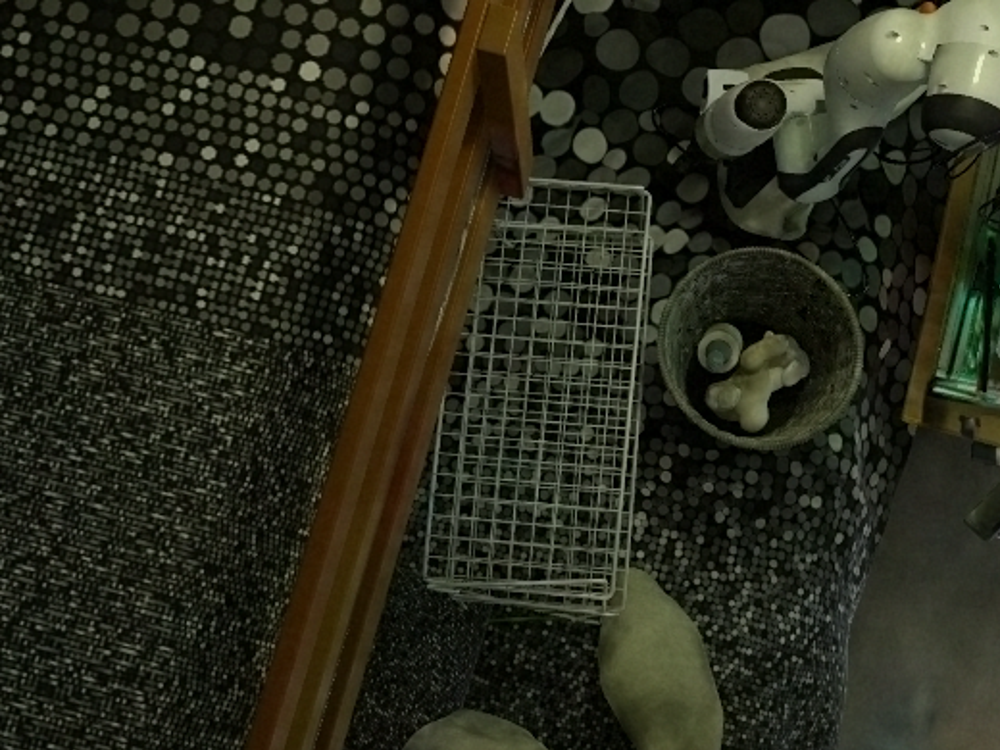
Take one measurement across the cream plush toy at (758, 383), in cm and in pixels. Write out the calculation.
True size ≈ 15.6 cm
Endpoints: (724, 418), (798, 345)
Size in the image = sqrt((798 - 724)^2 + (418 - 345)^2) = 104 px
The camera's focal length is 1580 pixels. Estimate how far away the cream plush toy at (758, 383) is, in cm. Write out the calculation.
Depth = focal length * true size / size in the image = 1580 * 15.6 / 104 = 237.0 cm
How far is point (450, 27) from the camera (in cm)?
161.0
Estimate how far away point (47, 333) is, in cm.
152.0
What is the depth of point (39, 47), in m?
1.575
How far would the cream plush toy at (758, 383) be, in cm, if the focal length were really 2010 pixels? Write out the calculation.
Depth = focal length * true size / size in the image = 2010 * 15.6 / 104 = 301.5 cm
